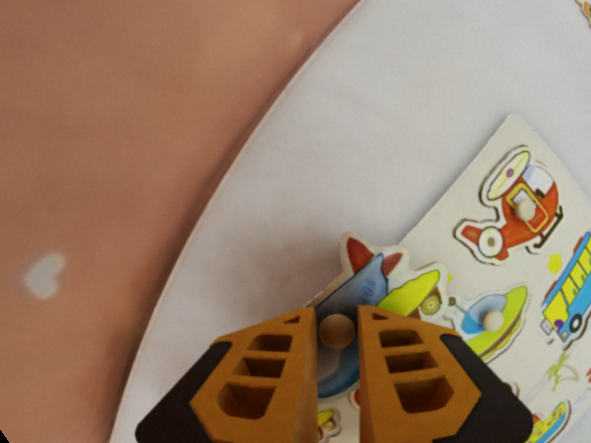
I want to know how far the surface at 333,182 is from the cream vehicle puzzle board at 582,277.

~0.182 meters

Could you estimate how far the cream vehicle puzzle board at 582,277 is from the camera?

~0.100 meters

depth of the surface at 343,154

~0.150 meters

Judge whether the surface at 499,291 lies more than 0.2 meters away from the camera. Answer yes or no.

no

What's the depth of the surface at 360,43 in this frame?

~0.153 meters

Give the depth of the surface at 333,182 relative to the camera.

~0.150 meters

